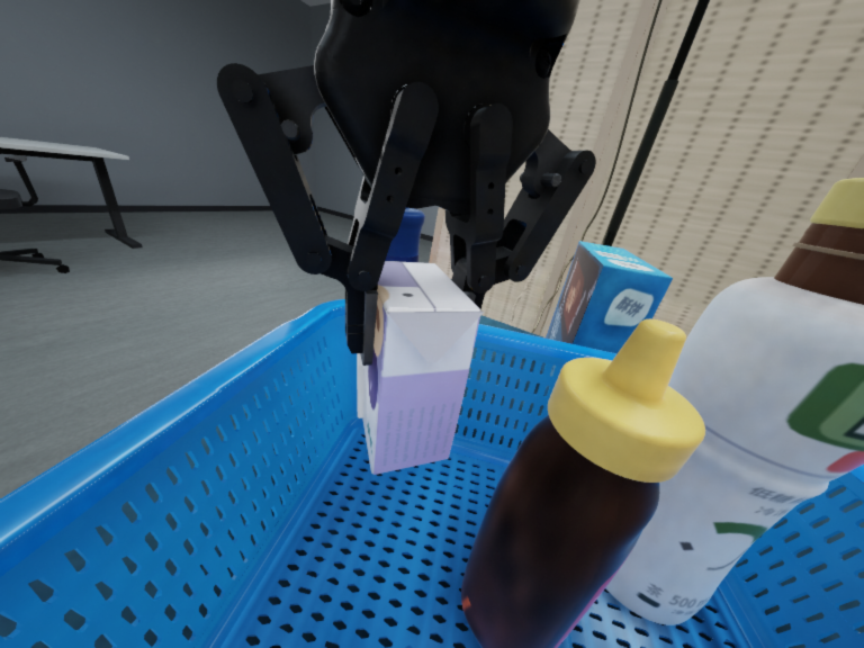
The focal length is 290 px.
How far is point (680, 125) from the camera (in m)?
0.689
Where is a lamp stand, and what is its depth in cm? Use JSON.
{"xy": [685, 47], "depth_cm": 49.9}
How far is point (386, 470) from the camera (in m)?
0.145
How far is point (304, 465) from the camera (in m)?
0.200
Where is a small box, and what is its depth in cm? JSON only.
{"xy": [399, 395], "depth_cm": 12.5}
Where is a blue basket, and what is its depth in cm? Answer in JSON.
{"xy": [169, 432], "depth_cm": 11.6}
